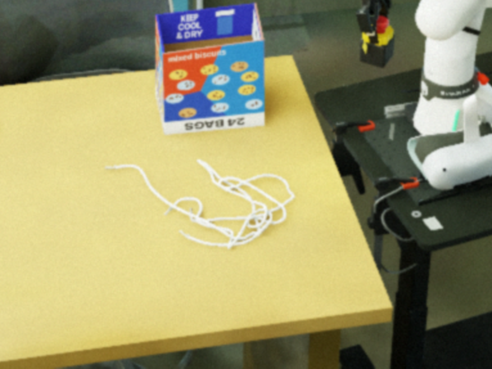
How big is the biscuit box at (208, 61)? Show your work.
Physical size ≈ 28.0 cm
Edges: (204, 9), (215, 129)
Apparent size = sqrt((215 - 204)^2 + (129 - 9)^2) = 121 px
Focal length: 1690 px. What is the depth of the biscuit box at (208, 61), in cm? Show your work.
Distance = focal length * physical size / apparent size = 1690 * 28.0 / 121 = 391.1 cm
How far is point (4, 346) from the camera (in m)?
3.32
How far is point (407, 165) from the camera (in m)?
3.76
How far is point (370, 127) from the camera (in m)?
3.86
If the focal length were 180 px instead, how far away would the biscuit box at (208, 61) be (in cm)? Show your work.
Distance = focal length * physical size / apparent size = 180 * 28.0 / 121 = 41.7 cm
